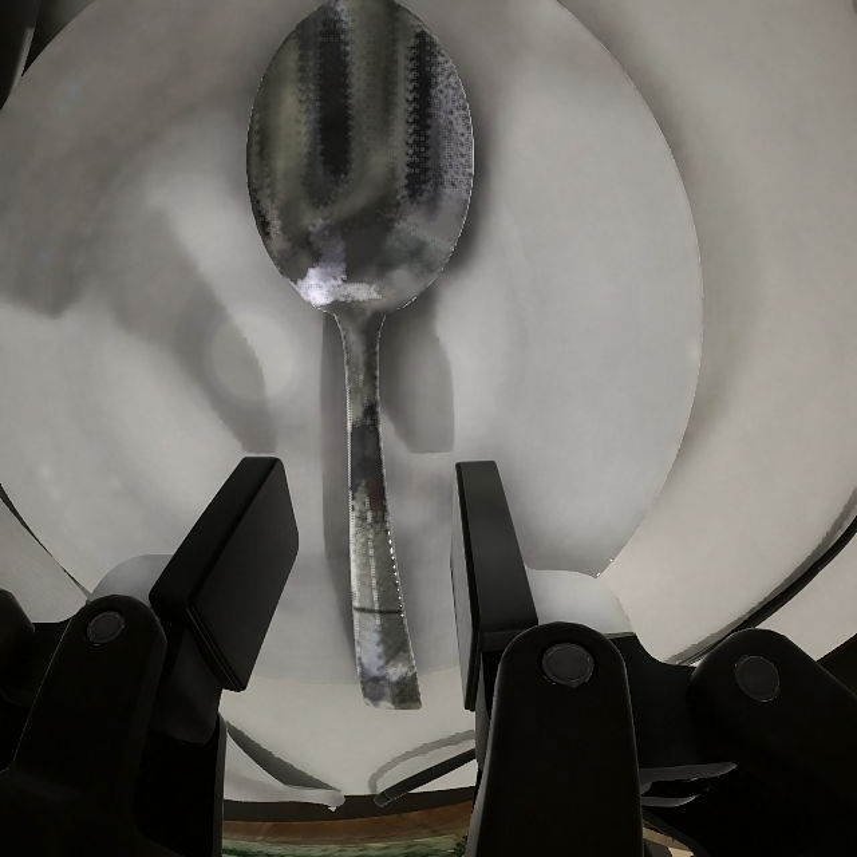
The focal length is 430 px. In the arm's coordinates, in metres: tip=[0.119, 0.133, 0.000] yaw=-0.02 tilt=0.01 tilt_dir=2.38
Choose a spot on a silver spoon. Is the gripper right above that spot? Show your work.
Silver spoon: at (379, 225)
Spot straight below the gripper: (378, 463)
Offset right in the image ≈ 0.002 m
Offset up in the image ≈ 0.048 m
Image right, in the arm's axes = (cos(yaw), sin(yaw)) = (cos(-0.02), sin(-0.02)) = (1.000, -0.020)
Image up, in the arm's axes = (-sin(yaw), cos(yaw)) = (0.020, 1.000)
Move = offset right × image right + offset up × image up = 0.002 × (1.000, -0.020) + 0.048 × (0.020, 1.000) = (0.003, 0.048) m
Target = tip + move = (0.119, 0.133) + (0.003, 0.048) = (0.122, 0.181) m
Length of the move = √(0.003² + 0.048²) = 0.048 m
Lined up (within 0.02 m)? 0.048 ≥ 0.02, so no
